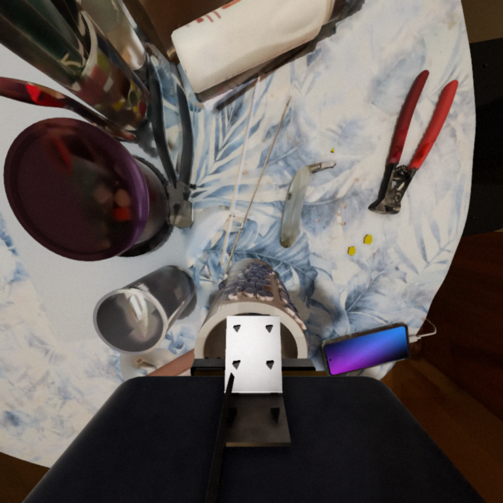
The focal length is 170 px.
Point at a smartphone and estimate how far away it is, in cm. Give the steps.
Pixel: (373, 352)
Edges: (324, 358), (409, 339)
Span in pixels = sqrt((409 - 324)^2 + (358 - 339)^2) = 87 px
Actual span ≈ 15.6 cm
Distance from the camera = focal length * actual span / span in pixels = 170 * 15.6 / 87 = 30.5 cm
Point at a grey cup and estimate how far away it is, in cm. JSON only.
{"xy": [153, 314], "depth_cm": 25.8}
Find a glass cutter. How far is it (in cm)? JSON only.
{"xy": [298, 183], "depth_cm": 23.1}
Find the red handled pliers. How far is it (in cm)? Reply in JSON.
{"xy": [393, 204], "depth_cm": 24.7}
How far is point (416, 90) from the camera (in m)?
0.219
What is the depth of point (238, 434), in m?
0.063
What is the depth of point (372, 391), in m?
0.082
